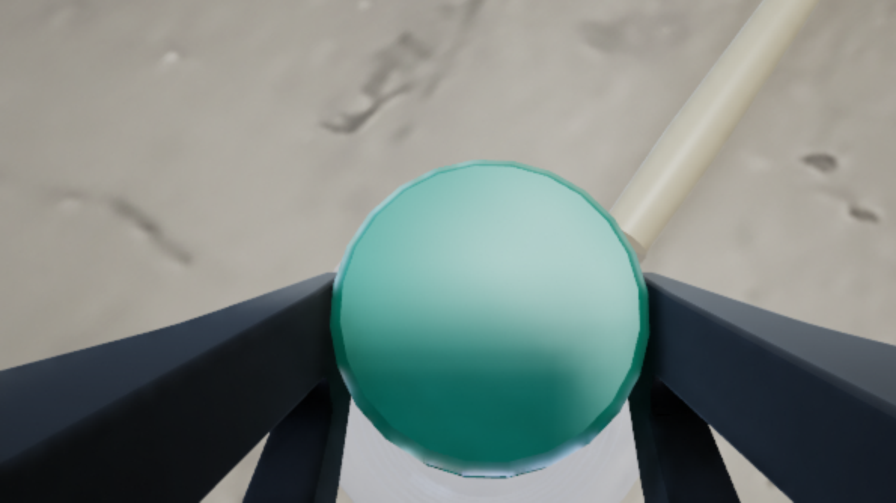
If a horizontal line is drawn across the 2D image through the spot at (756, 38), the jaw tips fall below it.
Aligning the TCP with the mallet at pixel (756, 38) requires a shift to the right.
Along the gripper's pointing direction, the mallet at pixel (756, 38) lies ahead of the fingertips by 24.8 centimeters.
